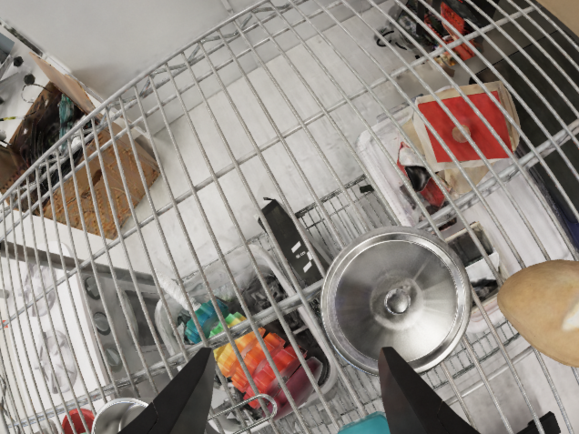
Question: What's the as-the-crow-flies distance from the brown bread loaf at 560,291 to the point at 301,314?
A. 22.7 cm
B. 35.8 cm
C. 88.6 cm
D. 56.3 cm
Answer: D

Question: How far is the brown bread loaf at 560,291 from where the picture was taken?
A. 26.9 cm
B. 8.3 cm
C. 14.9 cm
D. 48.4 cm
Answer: C

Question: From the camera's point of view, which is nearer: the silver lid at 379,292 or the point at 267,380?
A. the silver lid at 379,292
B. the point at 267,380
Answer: A

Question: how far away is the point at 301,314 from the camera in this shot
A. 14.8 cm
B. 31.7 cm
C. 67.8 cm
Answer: C

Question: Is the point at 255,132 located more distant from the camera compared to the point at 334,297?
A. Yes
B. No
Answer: A

